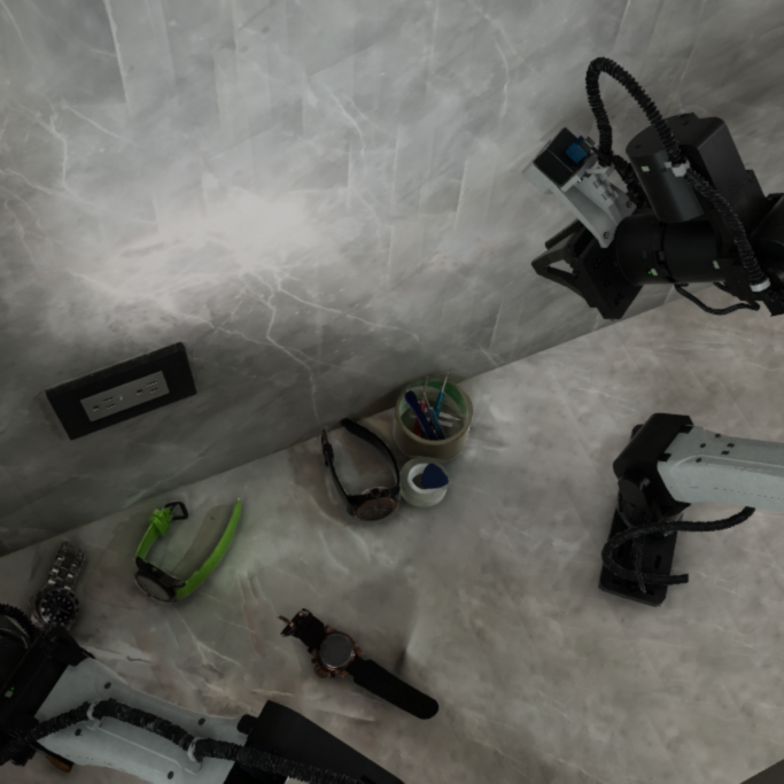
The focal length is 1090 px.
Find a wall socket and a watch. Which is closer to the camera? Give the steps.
Wall socket: pixel (74, 397), depth ≈ 90.6 cm
Watch: pixel (158, 579), depth ≈ 105.7 cm
Comparison: 90.6 < 105.7
Closer to the camera: wall socket
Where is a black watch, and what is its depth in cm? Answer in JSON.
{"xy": [388, 499], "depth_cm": 113.2}
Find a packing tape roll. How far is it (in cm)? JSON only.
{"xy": [411, 447], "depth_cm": 117.7}
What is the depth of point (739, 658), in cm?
112.6
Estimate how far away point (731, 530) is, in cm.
119.9
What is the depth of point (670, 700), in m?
1.095
